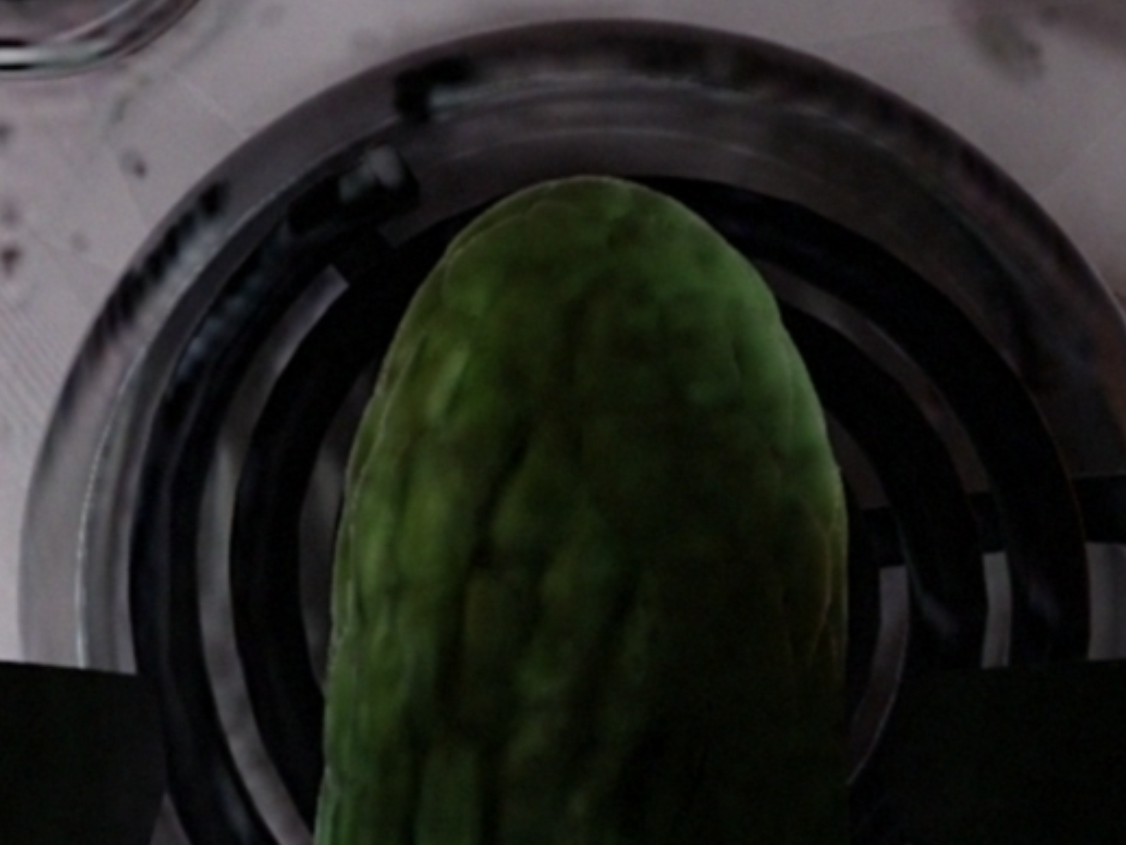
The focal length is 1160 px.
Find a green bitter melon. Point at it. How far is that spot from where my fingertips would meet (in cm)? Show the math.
Where the fingertips would meet: at (526, 724), depth ≈ 10.0 cm
Green bitter melon: at (634, 523), depth ≈ 7.7 cm
Forward = object depth − fingertip depth = 7.7 − 10.0 = -2.3 cm
Right of the fingertips ≈ 0.6 cm
Down from the fingertips ≈ -2.1 cm
Straight-line distance = √(forward² + right² + down²) = √((-2.3)² + 0.6² + (-2.1)²) = 3.2 cm
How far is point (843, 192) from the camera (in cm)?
13.7
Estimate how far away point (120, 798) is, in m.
0.09
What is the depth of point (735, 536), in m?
0.08
